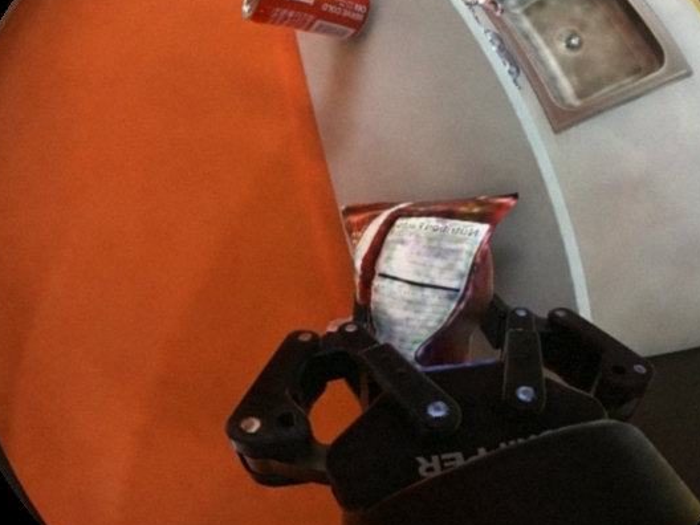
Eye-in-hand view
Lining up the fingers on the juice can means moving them 8 centimeters to the left and 21 centimeters up.
